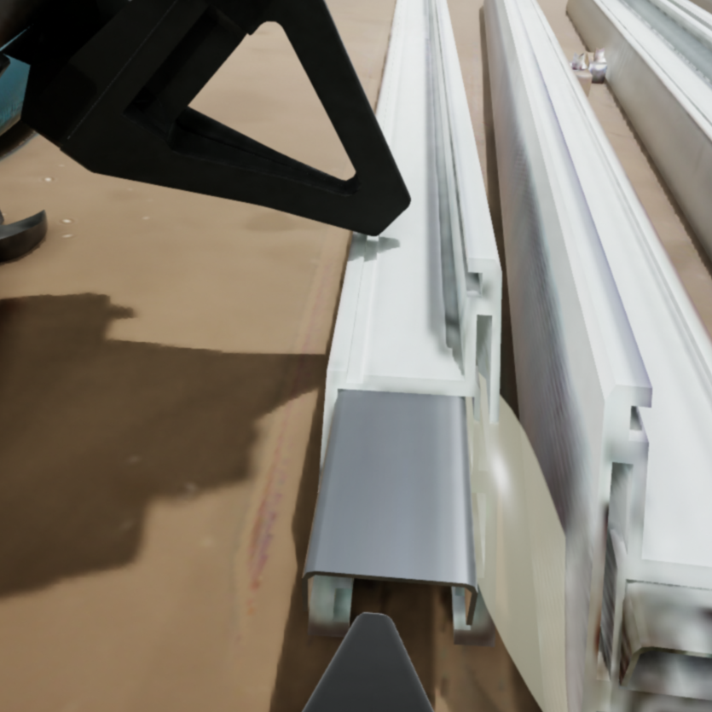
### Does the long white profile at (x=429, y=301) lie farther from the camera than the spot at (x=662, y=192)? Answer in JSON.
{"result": false}

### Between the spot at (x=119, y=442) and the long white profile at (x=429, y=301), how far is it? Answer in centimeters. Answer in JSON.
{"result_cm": 8.2}

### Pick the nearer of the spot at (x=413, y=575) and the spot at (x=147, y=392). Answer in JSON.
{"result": "spot at (x=413, y=575)"}

